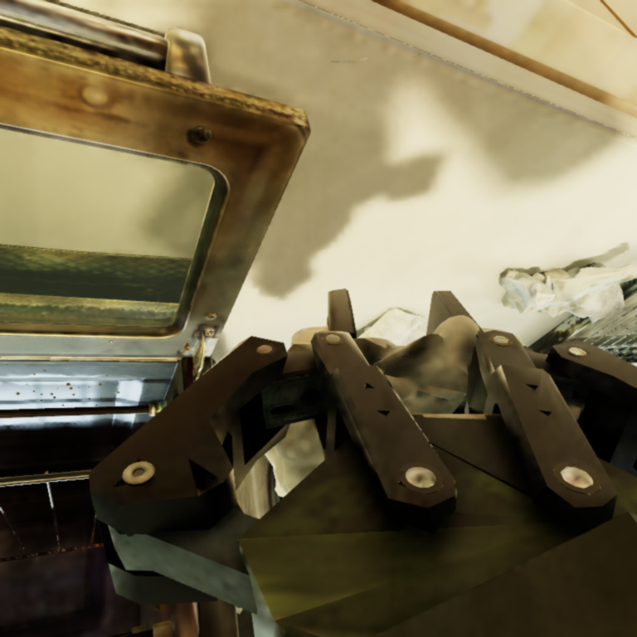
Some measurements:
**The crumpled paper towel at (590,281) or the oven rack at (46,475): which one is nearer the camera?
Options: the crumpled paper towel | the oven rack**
the oven rack

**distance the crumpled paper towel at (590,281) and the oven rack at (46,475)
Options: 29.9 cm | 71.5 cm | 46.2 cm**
46.2 cm

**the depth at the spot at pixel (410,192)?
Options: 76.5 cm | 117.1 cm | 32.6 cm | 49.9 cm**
32.6 cm

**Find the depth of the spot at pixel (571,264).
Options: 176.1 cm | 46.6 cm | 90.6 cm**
46.6 cm

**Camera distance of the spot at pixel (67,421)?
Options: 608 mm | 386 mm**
386 mm

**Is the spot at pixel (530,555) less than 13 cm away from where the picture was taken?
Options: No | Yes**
Yes

